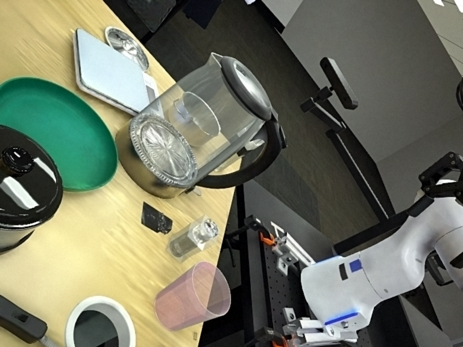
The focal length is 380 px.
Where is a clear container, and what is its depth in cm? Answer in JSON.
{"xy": [199, 234], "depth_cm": 56.5}
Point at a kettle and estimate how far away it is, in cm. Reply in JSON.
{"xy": [206, 129], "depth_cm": 56.1}
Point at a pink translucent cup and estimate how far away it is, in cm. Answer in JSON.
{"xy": [173, 314], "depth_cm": 48.9}
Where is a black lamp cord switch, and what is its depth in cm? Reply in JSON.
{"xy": [25, 323], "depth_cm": 35.8}
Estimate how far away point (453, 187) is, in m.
0.499
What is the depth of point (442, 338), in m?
1.382
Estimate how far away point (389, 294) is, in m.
0.773
